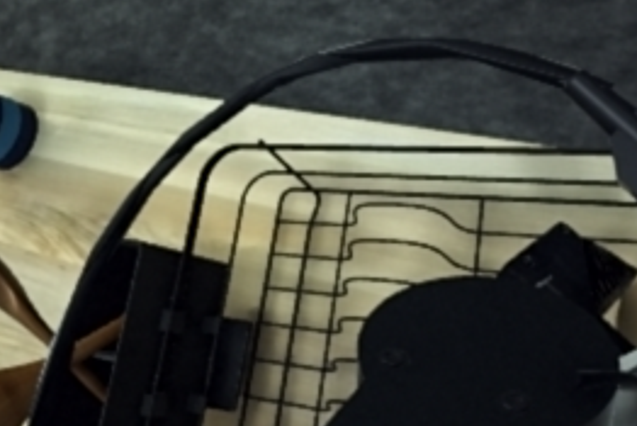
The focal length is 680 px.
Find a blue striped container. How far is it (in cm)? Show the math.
Pixel: (27, 115)
Edge pixels: (5, 170), (31, 107)
Apparent size = √((31 − 5)² + (170 − 107)²) = 68 px
Actual size ≈ 6.8 cm
Depth = focal length × actual size / apparent size = 680 × 6.8 / 68 = 68.0 cm
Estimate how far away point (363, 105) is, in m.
1.578
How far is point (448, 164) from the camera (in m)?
0.523
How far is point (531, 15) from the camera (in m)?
1.485
